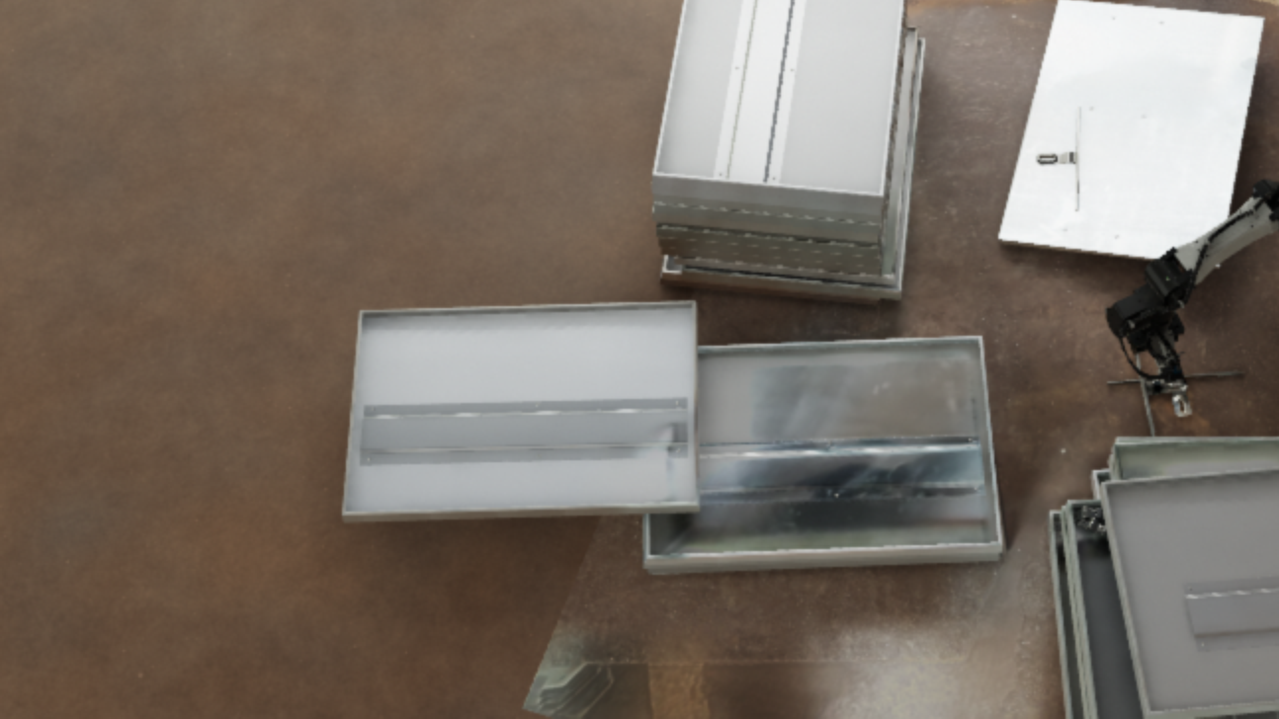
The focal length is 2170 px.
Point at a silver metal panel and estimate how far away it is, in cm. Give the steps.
Location: (1187, 157)
Edges: (1030, 112), (1240, 150)
Size in pixels = √((1240 − 1030)² + (150 − 112)²) = 213 px
True size ≈ 42.6 cm
Distance = focal length × true size ÷ size in pixels = 2170 × 42.6 ÷ 213 = 434.0 cm
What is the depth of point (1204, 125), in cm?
428.8
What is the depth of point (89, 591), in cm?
384.1
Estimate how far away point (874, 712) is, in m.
3.707
